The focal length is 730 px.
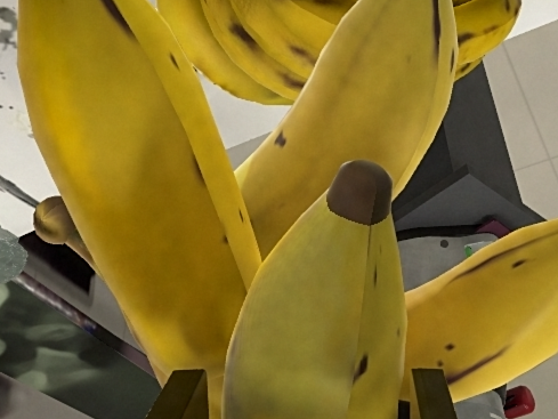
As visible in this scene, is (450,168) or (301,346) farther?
(450,168)

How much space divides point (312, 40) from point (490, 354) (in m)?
0.24

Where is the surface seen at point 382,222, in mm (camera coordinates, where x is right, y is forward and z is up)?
(15, 106, -2)

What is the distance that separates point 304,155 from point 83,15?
0.194 feet

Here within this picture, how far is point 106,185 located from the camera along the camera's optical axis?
13.0 cm

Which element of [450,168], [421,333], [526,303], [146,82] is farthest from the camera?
[450,168]

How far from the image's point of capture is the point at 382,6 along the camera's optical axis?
0.14 metres

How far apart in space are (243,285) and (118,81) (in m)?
0.06

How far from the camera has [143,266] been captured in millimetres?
143

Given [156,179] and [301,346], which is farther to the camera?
[156,179]

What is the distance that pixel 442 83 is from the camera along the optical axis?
14.8cm

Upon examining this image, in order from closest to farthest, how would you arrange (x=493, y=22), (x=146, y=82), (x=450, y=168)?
1. (x=146, y=82)
2. (x=493, y=22)
3. (x=450, y=168)

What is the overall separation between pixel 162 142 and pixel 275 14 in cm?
25.7

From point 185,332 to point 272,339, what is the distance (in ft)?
0.17

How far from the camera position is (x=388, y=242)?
10.9 centimetres

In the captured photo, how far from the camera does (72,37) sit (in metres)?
0.12

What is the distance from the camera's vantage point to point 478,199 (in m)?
0.65

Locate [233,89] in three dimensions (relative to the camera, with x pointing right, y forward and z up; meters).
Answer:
(-0.026, 0.429, 0.070)

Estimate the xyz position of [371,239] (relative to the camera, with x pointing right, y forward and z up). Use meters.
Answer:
(0.014, 0.105, -0.004)

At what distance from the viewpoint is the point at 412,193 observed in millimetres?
754

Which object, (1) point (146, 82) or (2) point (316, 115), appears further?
(2) point (316, 115)

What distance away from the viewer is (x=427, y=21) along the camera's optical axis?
14.1 cm

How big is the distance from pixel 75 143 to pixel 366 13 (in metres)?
0.06
